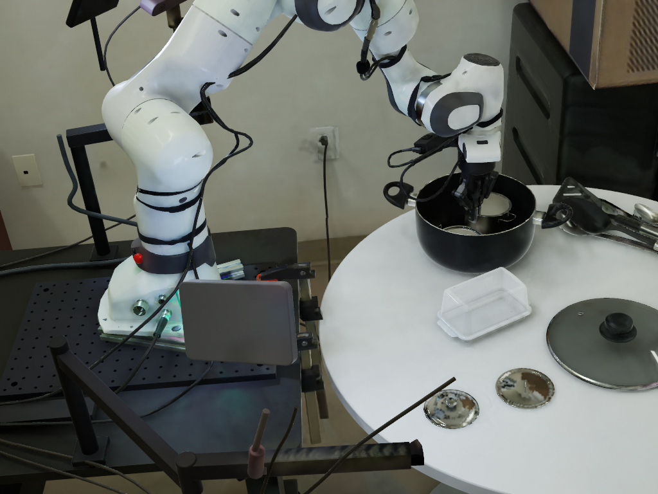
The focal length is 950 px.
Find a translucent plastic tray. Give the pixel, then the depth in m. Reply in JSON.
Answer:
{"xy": [484, 332], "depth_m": 1.710}

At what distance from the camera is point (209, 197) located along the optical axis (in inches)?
119.48

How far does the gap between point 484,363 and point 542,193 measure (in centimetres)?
58.1

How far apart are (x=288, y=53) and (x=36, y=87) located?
749mm

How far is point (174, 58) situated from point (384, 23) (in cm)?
35.4

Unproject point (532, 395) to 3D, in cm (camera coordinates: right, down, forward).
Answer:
(34.3, 25.1, 159.3)

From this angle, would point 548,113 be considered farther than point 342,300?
Yes

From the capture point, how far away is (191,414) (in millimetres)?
1486

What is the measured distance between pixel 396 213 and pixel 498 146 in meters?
1.366

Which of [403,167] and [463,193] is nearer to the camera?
[463,193]

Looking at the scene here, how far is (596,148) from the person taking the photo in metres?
2.272

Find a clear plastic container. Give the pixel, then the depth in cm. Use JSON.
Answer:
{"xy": [481, 298], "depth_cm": 169.8}

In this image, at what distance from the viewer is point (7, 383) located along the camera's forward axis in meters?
1.561

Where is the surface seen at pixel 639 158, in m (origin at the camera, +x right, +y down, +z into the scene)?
(0.752, -0.214, 2.296)

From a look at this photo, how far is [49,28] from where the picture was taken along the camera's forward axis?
2683mm

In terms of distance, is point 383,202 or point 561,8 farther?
point 383,202

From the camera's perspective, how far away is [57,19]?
267.0 cm

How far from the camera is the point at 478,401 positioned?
1596 mm

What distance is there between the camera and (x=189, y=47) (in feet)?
4.565
